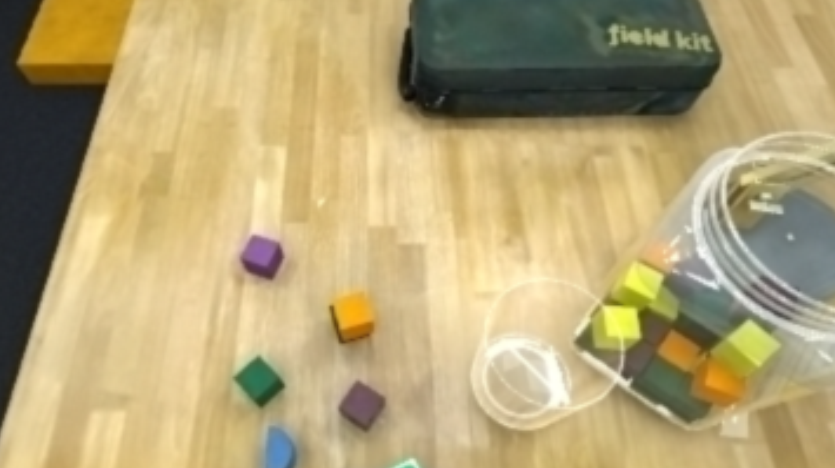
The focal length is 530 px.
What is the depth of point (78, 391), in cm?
41.9
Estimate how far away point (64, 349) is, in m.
0.435
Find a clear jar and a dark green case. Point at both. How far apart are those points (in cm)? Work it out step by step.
Clear jar: pixel (711, 276), depth ≈ 28.3 cm
Dark green case: pixel (612, 27), depth ≈ 50.6 cm
Offset in the image plane ≈ 24.8 cm
Depth offset = 50.6 - 28.3 = 22.3 cm
Distance = √(offset in the image plane² + depth offset²) = √(24.8² + 22.3²) = 33.4 cm
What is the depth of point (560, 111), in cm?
53.3
